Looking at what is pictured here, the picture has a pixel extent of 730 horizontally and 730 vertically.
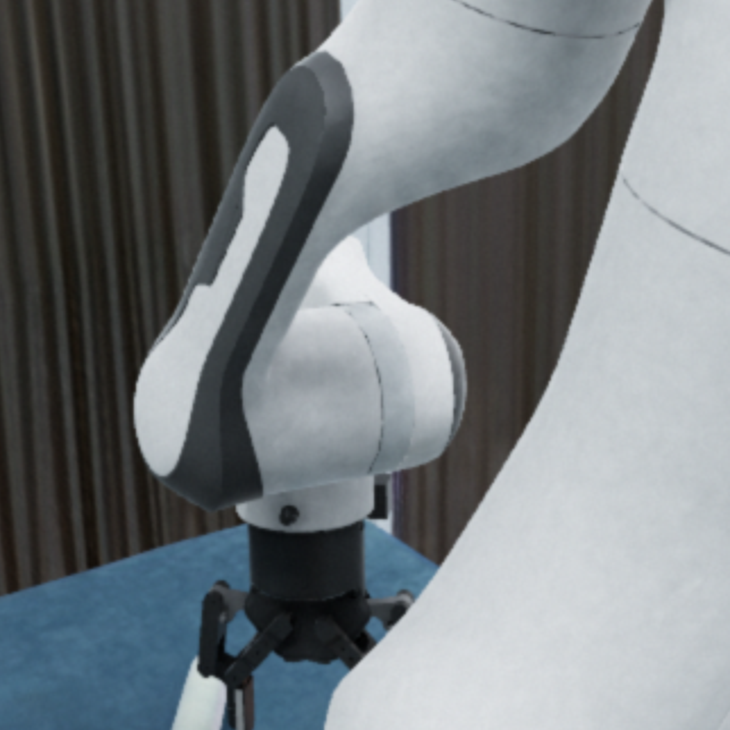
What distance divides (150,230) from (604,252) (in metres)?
0.996

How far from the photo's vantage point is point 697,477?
340 millimetres

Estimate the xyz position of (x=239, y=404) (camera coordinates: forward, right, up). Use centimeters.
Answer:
(57.2, -6.1, -1.9)

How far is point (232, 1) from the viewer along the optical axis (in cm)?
124.7

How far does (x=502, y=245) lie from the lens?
56.52 inches

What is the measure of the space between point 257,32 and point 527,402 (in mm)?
577

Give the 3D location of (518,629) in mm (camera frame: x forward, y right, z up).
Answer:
(365, 47, -81)

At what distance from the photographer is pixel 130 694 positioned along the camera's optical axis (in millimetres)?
1049

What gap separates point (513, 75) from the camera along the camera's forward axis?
0.464 meters

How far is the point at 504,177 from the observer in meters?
1.411

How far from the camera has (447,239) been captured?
139.8cm

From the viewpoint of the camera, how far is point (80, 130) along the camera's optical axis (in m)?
1.249

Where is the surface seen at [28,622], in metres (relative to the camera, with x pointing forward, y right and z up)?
(1.172, -0.332, -0.253)

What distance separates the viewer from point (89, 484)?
1.369 metres
